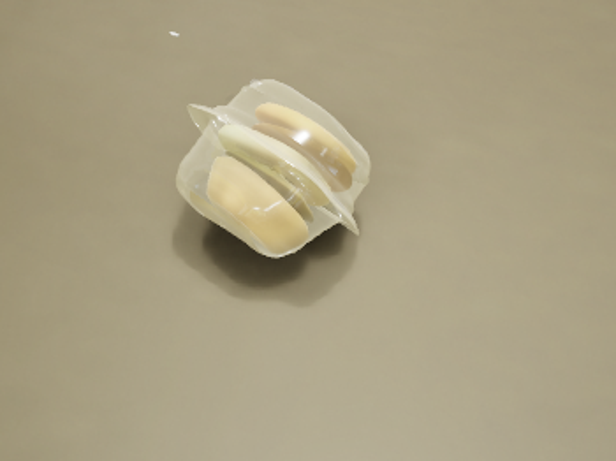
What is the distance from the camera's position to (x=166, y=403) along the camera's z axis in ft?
0.682

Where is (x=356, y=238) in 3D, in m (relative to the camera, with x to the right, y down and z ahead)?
(0.010, 0.002, 0.241)

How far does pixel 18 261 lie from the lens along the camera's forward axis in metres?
0.233

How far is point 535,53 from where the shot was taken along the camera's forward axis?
11.51 inches

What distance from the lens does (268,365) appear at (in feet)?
0.706

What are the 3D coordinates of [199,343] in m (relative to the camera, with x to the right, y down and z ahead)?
(-0.021, 0.022, 0.218)

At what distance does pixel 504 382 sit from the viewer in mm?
214

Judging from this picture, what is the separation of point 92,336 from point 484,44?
0.136m

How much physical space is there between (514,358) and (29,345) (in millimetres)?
95

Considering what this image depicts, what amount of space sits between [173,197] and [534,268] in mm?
80

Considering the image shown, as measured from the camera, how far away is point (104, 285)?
0.229m

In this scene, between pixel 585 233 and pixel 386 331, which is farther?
pixel 585 233

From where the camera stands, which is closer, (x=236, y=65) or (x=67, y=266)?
(x=67, y=266)

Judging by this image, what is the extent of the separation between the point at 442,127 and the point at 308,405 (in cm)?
9.0

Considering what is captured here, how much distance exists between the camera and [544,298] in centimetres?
23.0

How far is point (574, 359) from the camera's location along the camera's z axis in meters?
0.218

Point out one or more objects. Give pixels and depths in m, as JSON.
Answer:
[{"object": "clear plastic package", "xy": [300, 168], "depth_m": 0.211}]

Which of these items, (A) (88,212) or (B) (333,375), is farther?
(A) (88,212)
